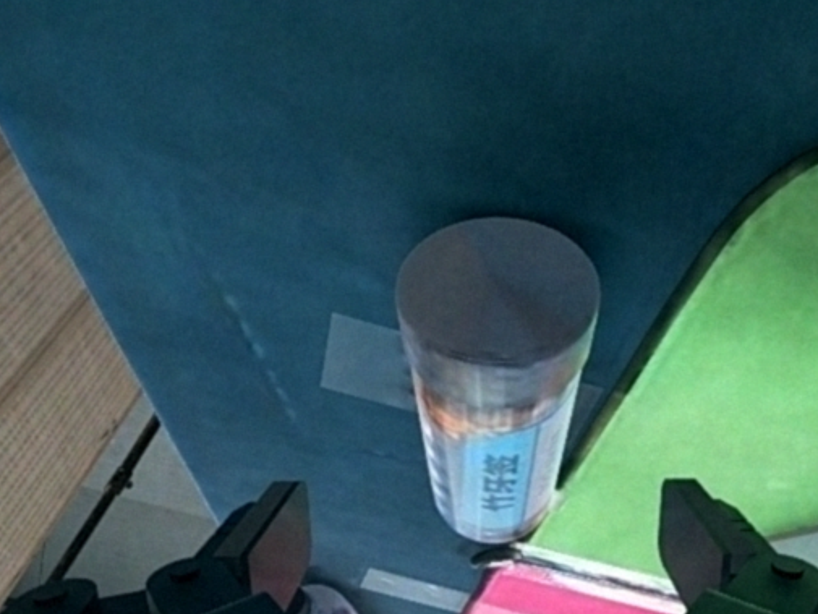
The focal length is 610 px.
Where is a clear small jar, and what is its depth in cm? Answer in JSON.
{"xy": [517, 454], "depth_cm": 18.0}
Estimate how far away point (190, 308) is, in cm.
24.1
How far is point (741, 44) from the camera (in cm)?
12.8
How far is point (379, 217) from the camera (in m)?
0.185
